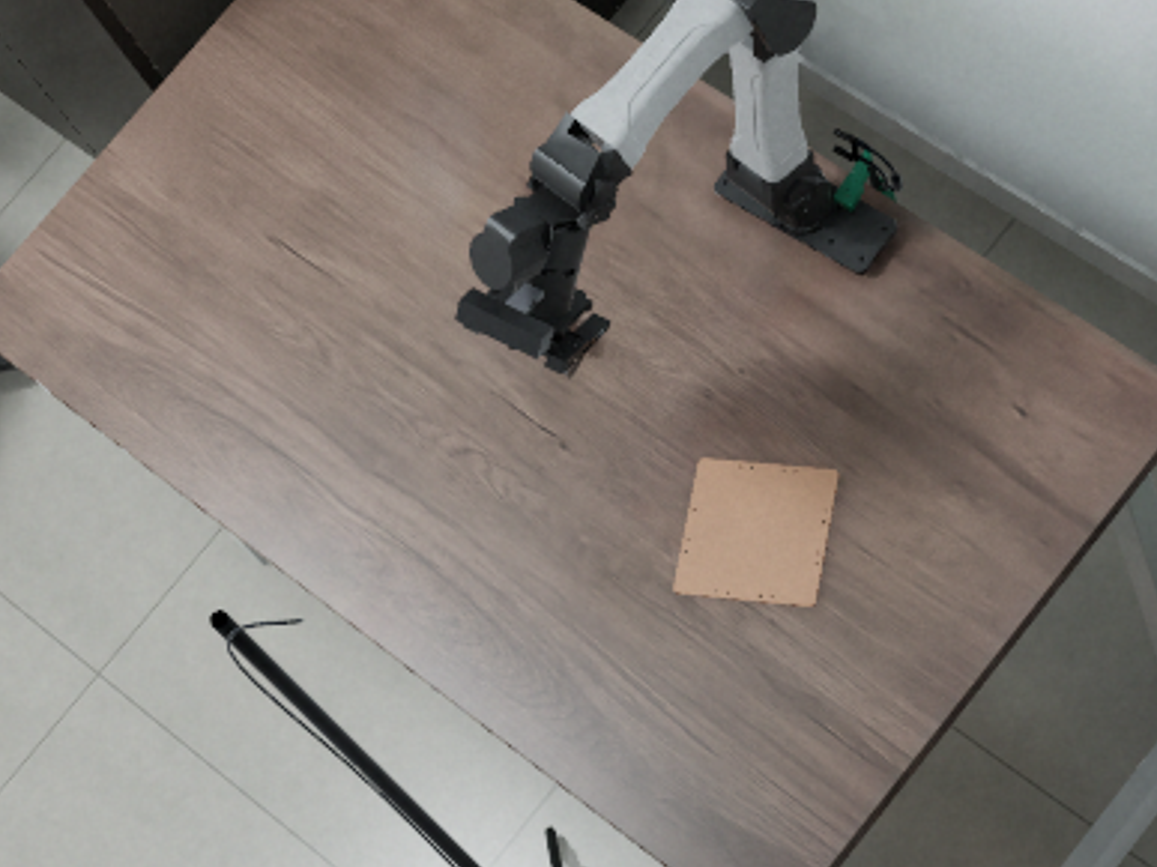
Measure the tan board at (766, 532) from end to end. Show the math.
Physical span ≈ 15.1 cm
Opposite edges: (684, 524), (828, 539)
Apparent span = √((828 - 684)² + (539 - 524)²) = 145 px
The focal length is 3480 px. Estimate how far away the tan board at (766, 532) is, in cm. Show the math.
Depth = focal length · physical span / apparent span = 3480 · 15.1 / 145 = 362.4 cm
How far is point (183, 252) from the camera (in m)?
3.853
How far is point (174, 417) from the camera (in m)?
3.767
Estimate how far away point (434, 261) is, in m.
3.764
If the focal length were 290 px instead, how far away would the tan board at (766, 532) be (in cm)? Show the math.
Depth = focal length · physical span / apparent span = 290 · 15.1 / 145 = 30.2 cm
